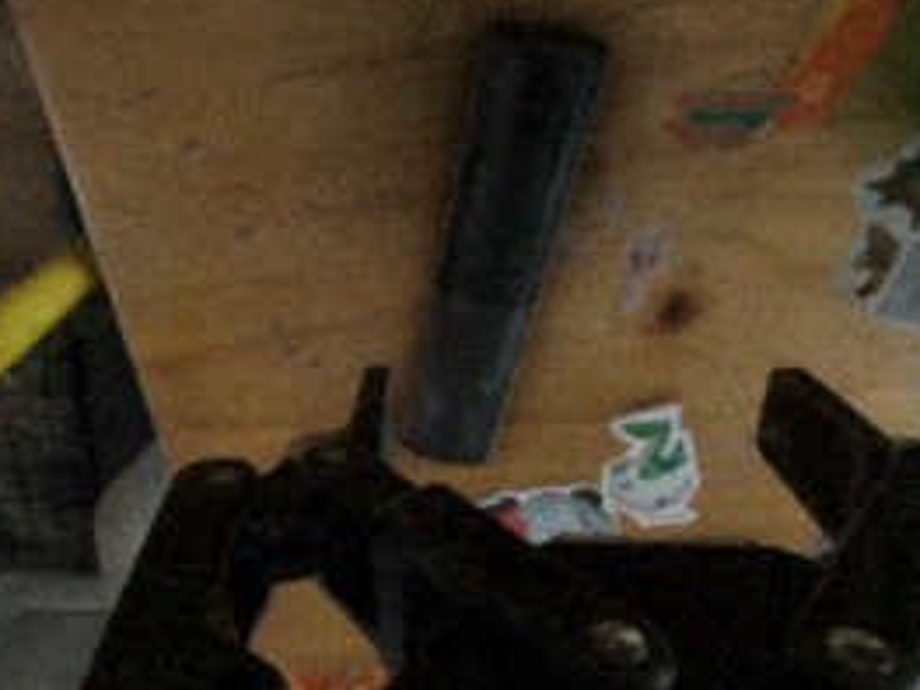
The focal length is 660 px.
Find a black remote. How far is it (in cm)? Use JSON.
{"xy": [547, 75], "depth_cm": 18.8}
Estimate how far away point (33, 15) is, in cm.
19.8
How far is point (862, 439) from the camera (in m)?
0.12
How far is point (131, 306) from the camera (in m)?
0.24
